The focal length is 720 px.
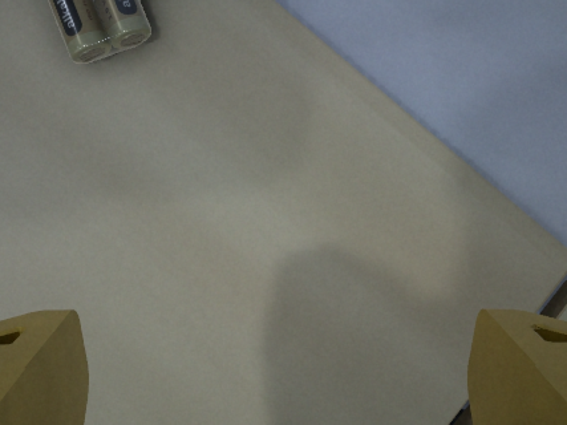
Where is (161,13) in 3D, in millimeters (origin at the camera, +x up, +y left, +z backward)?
(69, 43, -251)

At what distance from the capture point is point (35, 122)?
24.3 cm

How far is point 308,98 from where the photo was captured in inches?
9.90

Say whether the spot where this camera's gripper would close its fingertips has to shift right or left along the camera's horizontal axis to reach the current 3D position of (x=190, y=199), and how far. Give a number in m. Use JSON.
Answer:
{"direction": "left", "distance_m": 0.031}

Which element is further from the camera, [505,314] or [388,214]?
[388,214]

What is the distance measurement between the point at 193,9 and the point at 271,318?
110 millimetres

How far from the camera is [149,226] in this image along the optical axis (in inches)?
9.51

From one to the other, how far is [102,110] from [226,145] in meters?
0.044

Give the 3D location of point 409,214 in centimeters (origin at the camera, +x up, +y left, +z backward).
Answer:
(-0.1, -4.3, -24.9)

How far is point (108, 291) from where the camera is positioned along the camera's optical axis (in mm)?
238

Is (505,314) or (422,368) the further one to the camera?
(422,368)

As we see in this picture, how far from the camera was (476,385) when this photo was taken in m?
0.098

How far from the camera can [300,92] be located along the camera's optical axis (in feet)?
0.825

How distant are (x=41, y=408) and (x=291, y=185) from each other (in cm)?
17.4

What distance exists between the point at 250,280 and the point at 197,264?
0.019m

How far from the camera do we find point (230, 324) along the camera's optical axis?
0.240m

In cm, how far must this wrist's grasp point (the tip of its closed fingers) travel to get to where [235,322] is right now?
14.4

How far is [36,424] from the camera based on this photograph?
77 millimetres

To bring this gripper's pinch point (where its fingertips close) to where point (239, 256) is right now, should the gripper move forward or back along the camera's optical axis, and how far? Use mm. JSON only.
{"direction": "forward", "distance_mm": 145}

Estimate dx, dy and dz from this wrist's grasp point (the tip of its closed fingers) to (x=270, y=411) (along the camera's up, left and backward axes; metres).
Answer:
(-0.049, 0.004, -0.140)

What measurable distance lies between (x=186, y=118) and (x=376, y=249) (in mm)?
79

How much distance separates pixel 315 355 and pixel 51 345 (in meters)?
0.166

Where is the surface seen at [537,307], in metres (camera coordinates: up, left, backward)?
(-0.033, -0.087, -0.249)

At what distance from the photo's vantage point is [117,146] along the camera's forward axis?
0.244 m
